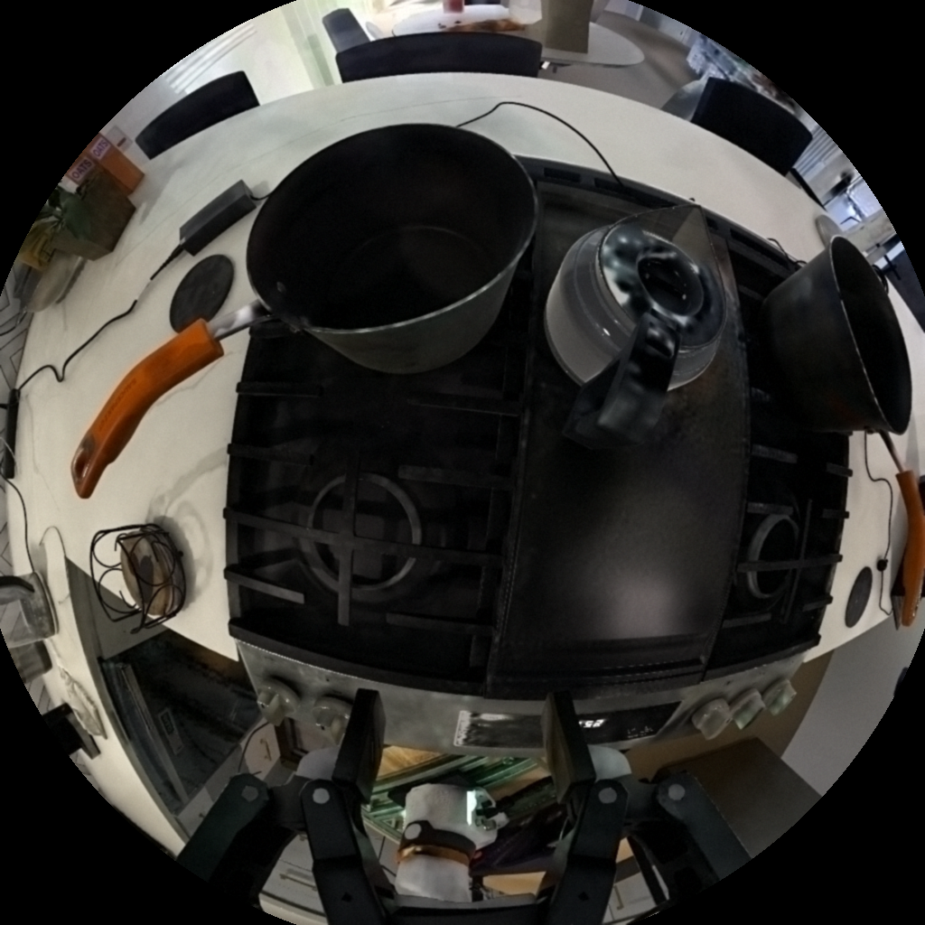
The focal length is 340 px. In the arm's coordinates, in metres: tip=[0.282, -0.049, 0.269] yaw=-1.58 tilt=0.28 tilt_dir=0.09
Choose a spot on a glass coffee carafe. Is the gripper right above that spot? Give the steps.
Glass coffee carafe: pixel (609, 331)
Going straight down, the gripper lands at: (468, 557)
Offset right in the image ≈ 0.083 m
Offset up in the image ≈ 0.162 m
Image right, in the arm's axes = (cos(yaw), sin(yaw)) = (cos(-1.58), sin(-1.58)) = (-0.009, -1.000)
Image up, in the arm's axes = (-sin(yaw), cos(yaw)) = (1.000, -0.009)
Move = offset right * image right + offset up * image up = 0.083 * (-0.009, -1.000) + 0.162 * (1.000, -0.009) = (0.161, -0.084) m
New position = tip + move = (0.282, -0.049) + (0.161, -0.084) = (0.443, -0.133) m
Distance to move = sqrt(0.161^2 + (-0.084)^2) = 0.182 m
Lined up (within 0.02 m)? 0.182 >= 0.02, so no
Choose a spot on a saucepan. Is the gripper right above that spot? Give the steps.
Saucepan: pixel (450, 219)
Going straight down, the gripper lands at: (468, 557)
Offset right in the image ≈ -0.015 m
Offset up in the image ≈ 0.292 m
Image right, in the arm's axes = (cos(yaw), sin(yaw)) = (cos(-1.58), sin(-1.58)) = (-0.009, -1.000)
Image up, in the arm's axes = (-sin(yaw), cos(yaw)) = (1.000, -0.009)
Move = offset right * image right + offset up * image up = -0.015 * (-0.009, -1.000) + 0.292 * (1.000, -0.009) = (0.292, 0.012) m
New position = tip + move = (0.282, -0.049) + (0.292, 0.012) = (0.574, -0.037) m
Distance to move = sqrt(0.292^2 + 0.012^2) = 0.292 m
Lined up (within 0.02 m)? 0.292 >= 0.02, so no
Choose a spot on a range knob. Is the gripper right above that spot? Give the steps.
Range knob: pixel (719, 716)
Going straight down, the gripper lands at: (468, 557)
Offset right in the image ≈ 0.302 m
Offset up in the image ≈ -0.215 m
Image right, in the arm's axes = (cos(yaw), sin(yaw)) = (cos(-1.58), sin(-1.58)) = (-0.009, -1.000)
Image up, in the arm's axes = (-sin(yaw), cos(yaw)) = (1.000, -0.009)
Move = offset right * image right + offset up * image up = 0.302 * (-0.009, -1.000) + (-0.215) * (1.000, -0.009) = (-0.218, -0.300) m
New position = tip + move = (0.282, -0.049) + (-0.218, -0.300) = (0.064, -0.349) m
Distance to move = sqrt((-0.218)^2 + (-0.300)^2) = 0.371 m
Lined up (within 0.02 m)? 0.371 >= 0.02, so no
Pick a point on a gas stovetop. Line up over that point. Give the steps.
Gas stovetop: pixel (233, 500)
Going straight down, the gripper lands at: (468, 557)
Offset right in the image ≈ -0.220 m
Offset up in the image ≈ 0.052 m
Image right, in the arm's axes = (cos(yaw), sin(yaw)) = (cos(-1.58), sin(-1.58)) = (-0.009, -1.000)
Image up, in the arm's axes = (-sin(yaw), cos(yaw)) = (1.000, -0.009)
Move = offset right * image right + offset up * image up = -0.220 * (-0.009, -1.000) + 0.052 * (1.000, -0.009) = (0.054, 0.220) m
New position = tip + move = (0.282, -0.049) + (0.054, 0.220) = (0.336, 0.171) m
Distance to move = sqrt(0.054^2 + 0.220^2) = 0.227 m
Lined up to begin with (within 0.02 m)? 0.227 >= 0.02, so no
